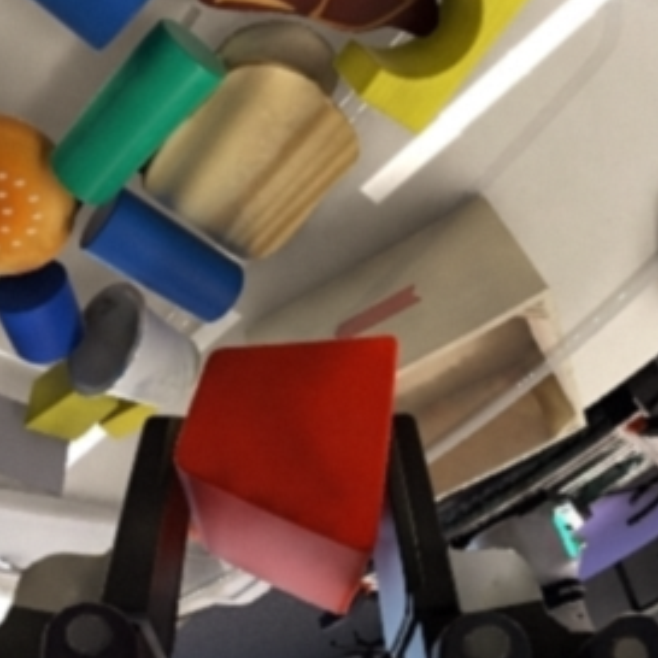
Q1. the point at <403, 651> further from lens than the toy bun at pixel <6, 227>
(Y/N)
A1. N

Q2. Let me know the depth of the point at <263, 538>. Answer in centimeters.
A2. 8.1 cm

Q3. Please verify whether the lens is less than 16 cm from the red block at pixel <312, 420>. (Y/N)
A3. Y

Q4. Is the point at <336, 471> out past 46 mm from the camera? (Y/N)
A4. Y

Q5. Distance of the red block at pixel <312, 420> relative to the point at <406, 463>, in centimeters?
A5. 1.6 cm

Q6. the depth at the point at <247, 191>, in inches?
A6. 7.6 in

